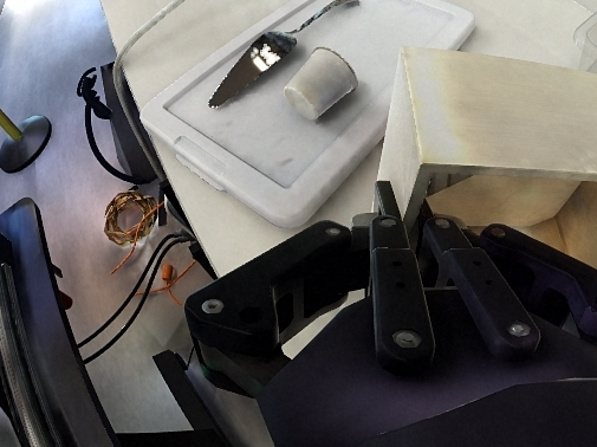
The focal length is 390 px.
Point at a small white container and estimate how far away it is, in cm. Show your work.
Position in the image: (319, 91)
Edge pixels: (295, 108), (345, 59)
Size in the image = sqrt((345 - 295)^2 + (108 - 59)^2) = 70 px
Real size ≈ 5.7 cm
Distance from the camera = focal length * real size / size in the image = 390 * 5.7 / 70 = 31.8 cm
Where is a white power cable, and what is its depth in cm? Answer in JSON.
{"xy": [119, 59], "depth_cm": 38.7}
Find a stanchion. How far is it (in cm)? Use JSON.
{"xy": [25, 153], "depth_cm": 141.7}
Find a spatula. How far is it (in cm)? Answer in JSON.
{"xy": [259, 63], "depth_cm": 34.8}
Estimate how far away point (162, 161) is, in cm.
31.4
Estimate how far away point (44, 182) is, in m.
1.368
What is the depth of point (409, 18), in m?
0.402
